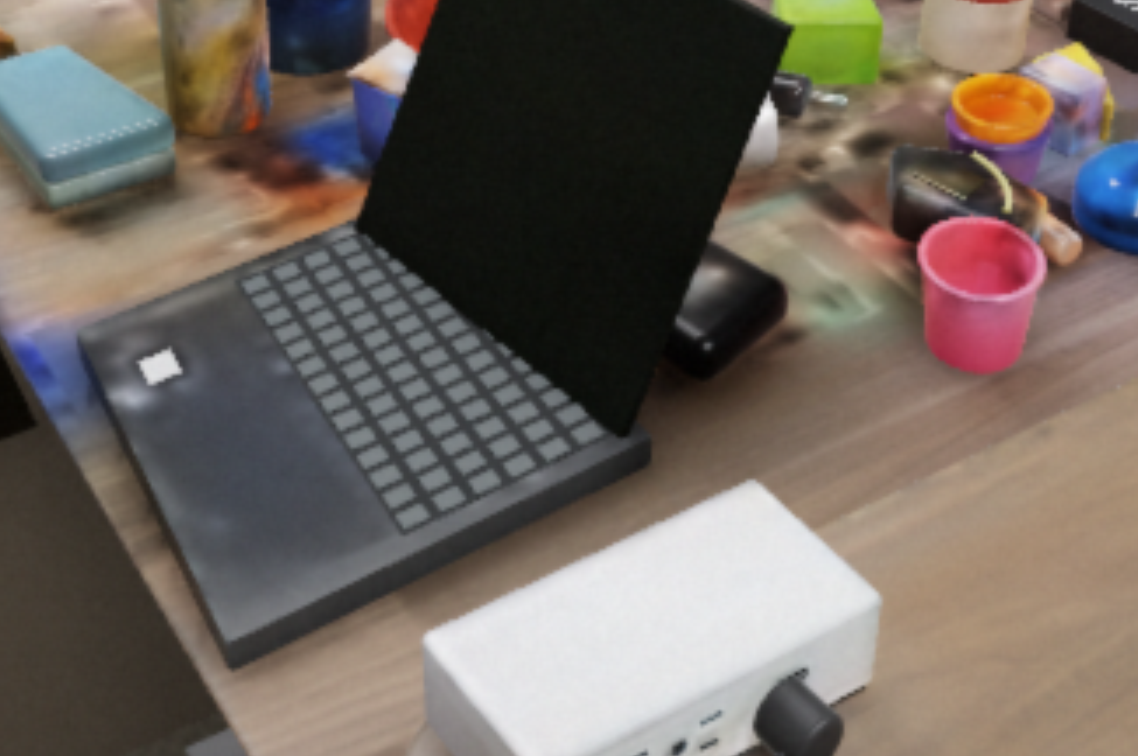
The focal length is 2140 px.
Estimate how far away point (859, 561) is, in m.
0.800
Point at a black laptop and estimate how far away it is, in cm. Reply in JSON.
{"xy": [285, 435], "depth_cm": 100.8}
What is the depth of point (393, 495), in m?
0.975
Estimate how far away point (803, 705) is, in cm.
69.9
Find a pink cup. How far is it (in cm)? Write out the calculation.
Position in the image: (982, 323)
Endpoints: (982, 217), (982, 373)
Size in the image = 373 - 217 = 156 px
True size ≈ 8.0 cm
Depth = focal length * true size / size in the image = 2140 * 8.0 / 156 = 109.7 cm
